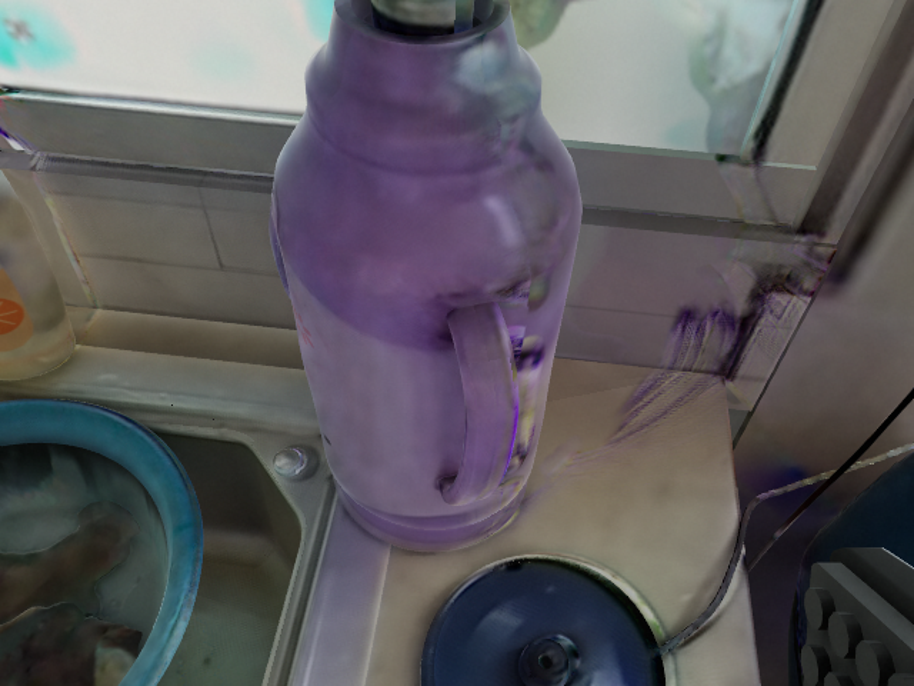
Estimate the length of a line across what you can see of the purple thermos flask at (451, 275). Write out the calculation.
Actual size ≈ 15.1 cm
Endpoints: (279, 275), (570, 275)
Apparent size = 570 − 279 = 291 px
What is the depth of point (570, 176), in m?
0.384
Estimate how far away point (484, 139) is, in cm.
33.0
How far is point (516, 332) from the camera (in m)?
0.394
